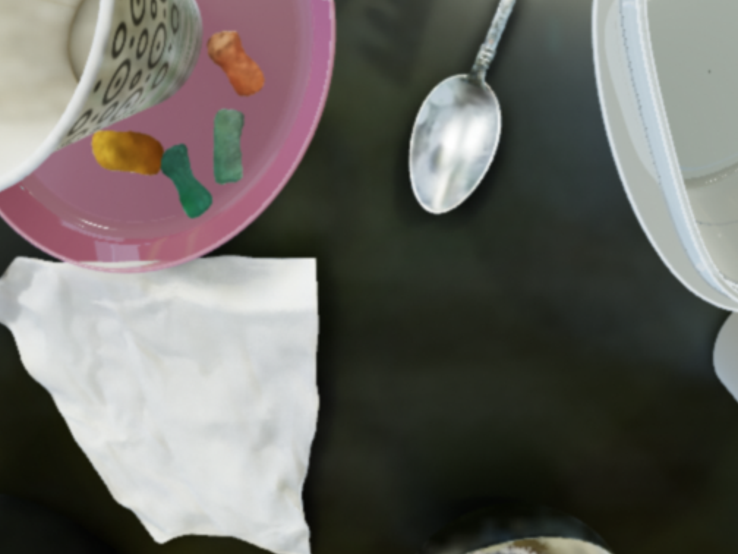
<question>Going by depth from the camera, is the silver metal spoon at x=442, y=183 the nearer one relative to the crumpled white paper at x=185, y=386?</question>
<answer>yes</answer>
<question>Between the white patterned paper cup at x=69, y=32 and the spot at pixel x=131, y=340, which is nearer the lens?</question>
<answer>The white patterned paper cup at x=69, y=32 is closest.</answer>
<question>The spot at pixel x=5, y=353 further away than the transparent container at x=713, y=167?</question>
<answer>yes</answer>
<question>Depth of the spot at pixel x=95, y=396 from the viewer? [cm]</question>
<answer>Roughly 26.2 cm from the viewpoint.</answer>
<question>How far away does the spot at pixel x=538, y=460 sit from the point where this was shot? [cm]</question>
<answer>27.8 cm, roughly.</answer>
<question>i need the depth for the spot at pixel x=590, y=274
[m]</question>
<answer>Depth: 0.240 m.</answer>
